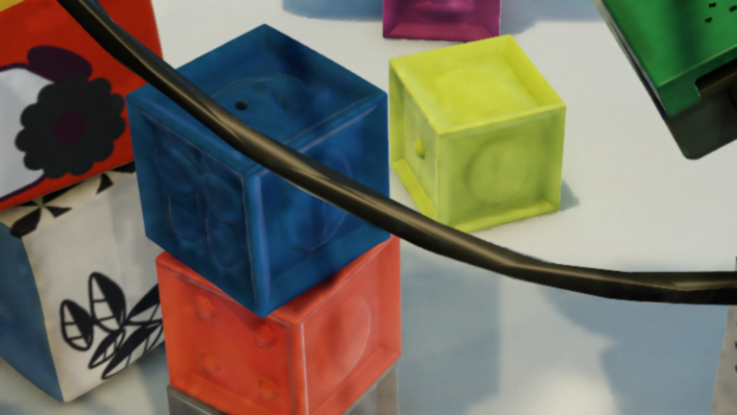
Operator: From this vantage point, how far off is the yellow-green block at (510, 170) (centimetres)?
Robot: 71.9
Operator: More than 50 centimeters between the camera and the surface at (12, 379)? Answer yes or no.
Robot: yes
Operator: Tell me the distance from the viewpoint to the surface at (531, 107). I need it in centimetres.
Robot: 71.4
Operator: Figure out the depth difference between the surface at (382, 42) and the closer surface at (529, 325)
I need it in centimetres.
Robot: 15.2
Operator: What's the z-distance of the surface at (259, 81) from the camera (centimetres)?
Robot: 53.4
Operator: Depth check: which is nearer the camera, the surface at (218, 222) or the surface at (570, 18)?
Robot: surface at (218, 222)
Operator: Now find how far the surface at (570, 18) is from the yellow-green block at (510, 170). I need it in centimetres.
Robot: 15.6
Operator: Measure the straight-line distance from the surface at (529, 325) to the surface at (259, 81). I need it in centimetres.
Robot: 19.6
